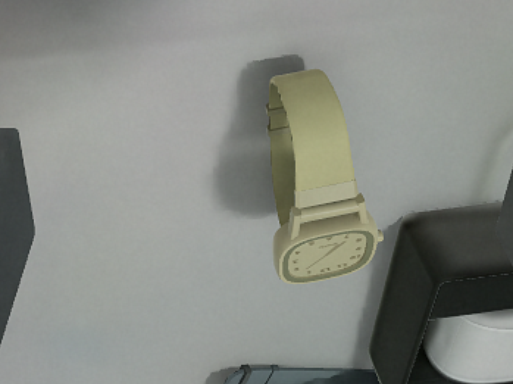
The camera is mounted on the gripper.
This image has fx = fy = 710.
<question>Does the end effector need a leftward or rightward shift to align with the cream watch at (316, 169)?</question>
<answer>right</answer>
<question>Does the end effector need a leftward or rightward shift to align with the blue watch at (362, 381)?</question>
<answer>right</answer>
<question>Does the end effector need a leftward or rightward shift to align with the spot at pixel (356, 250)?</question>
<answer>right</answer>
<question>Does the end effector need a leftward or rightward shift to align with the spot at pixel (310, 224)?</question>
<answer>right</answer>
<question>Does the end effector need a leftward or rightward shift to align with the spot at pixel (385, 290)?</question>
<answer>right</answer>
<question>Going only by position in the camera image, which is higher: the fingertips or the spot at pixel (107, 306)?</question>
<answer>the fingertips</answer>
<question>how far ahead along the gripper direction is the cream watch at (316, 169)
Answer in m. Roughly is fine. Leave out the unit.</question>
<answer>0.10</answer>
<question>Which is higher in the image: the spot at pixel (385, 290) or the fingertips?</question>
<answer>the fingertips</answer>
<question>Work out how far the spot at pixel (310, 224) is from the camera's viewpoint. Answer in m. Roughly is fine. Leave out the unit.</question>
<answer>0.22</answer>
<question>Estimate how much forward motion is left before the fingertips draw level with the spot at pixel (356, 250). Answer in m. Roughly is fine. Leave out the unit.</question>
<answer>0.10</answer>
